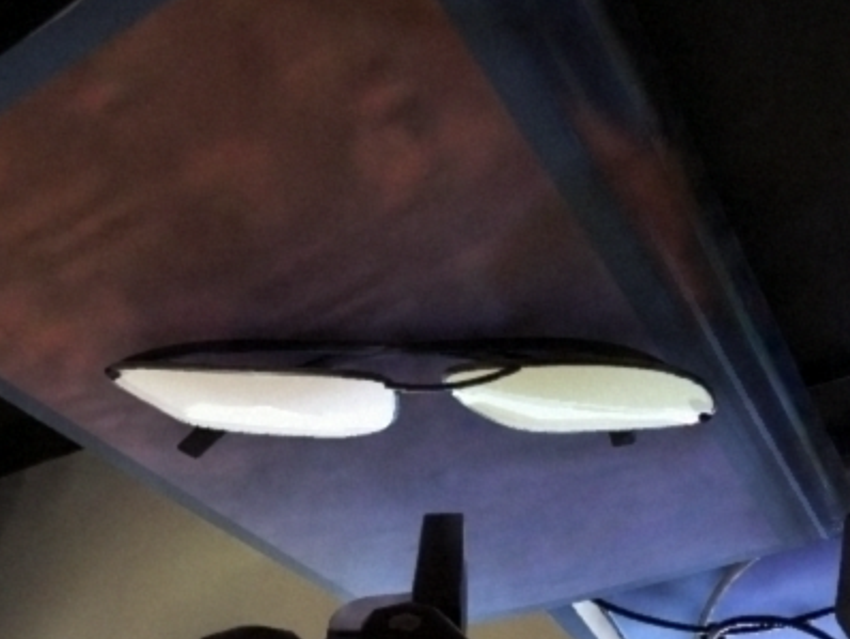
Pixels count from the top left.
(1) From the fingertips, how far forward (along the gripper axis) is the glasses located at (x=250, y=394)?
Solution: 2.8 cm
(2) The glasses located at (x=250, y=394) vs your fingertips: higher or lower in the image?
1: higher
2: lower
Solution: 1
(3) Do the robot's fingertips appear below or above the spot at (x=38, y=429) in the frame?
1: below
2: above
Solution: 1
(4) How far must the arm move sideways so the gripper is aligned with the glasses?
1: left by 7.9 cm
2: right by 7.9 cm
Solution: 1
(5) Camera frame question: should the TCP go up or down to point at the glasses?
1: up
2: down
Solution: 1
